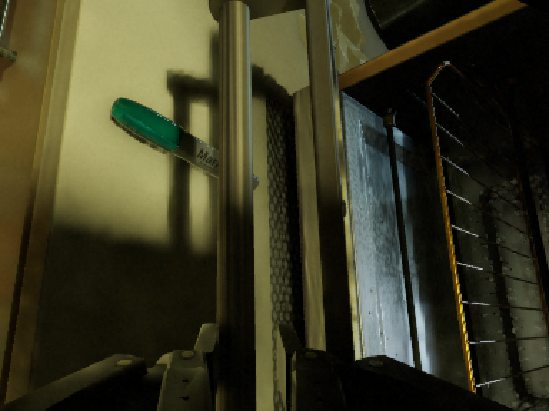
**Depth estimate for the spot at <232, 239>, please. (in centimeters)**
17.7

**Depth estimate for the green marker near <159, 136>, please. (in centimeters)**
28.9

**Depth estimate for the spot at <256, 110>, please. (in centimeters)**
41.1

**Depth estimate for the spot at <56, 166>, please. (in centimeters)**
25.2

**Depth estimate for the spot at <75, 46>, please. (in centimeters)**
27.6

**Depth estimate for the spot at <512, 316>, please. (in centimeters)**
52.0

